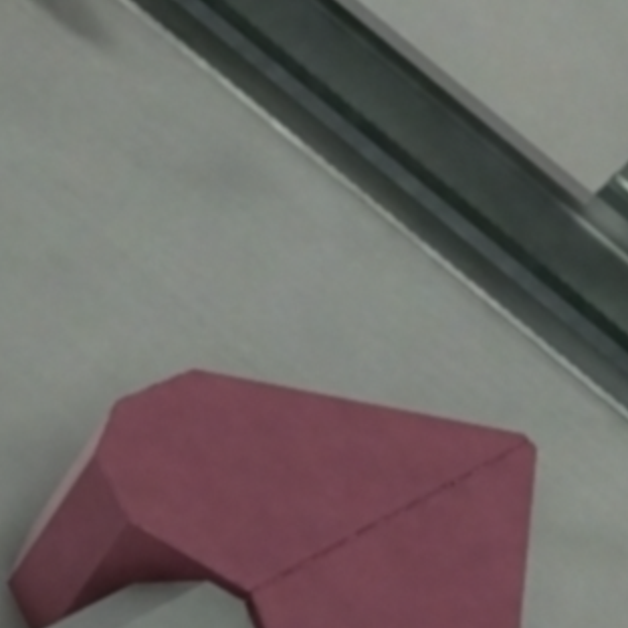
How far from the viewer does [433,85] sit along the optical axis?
1.518 feet

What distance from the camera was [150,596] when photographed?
313mm

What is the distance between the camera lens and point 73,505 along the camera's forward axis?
0.322 meters

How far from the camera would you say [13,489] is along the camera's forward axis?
0.344 meters

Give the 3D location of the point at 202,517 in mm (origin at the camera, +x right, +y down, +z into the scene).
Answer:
(-12, 23, 320)

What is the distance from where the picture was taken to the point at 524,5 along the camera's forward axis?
0.480 m

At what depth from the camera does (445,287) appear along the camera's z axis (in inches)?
16.50

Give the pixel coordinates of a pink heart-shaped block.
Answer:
[229, 606]

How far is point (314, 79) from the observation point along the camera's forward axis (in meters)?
0.478

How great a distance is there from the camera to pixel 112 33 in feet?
1.384
